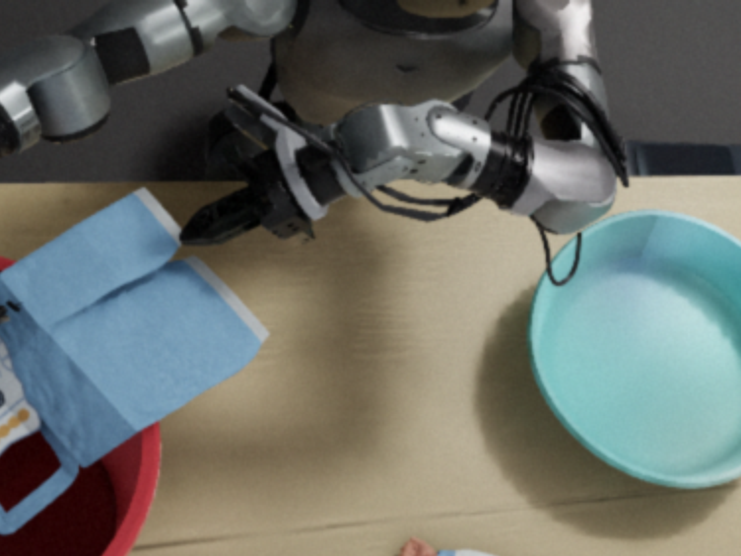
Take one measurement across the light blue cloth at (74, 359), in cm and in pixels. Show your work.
True size ≈ 15.8 cm
Endpoints: (10, 268), (130, 437)
Apparent size = sqrt((130 - 10)^2 + (437 - 268)^2) = 207 px
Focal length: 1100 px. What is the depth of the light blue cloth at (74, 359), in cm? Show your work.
Distance = focal length * true size / apparent size = 1100 * 15.8 / 207 = 84.0 cm
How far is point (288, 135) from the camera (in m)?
0.865
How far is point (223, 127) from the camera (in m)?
1.323
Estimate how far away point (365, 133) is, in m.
0.846
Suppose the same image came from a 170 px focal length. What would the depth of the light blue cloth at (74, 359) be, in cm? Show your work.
Distance = focal length * true size / apparent size = 170 * 15.8 / 207 = 13.0 cm
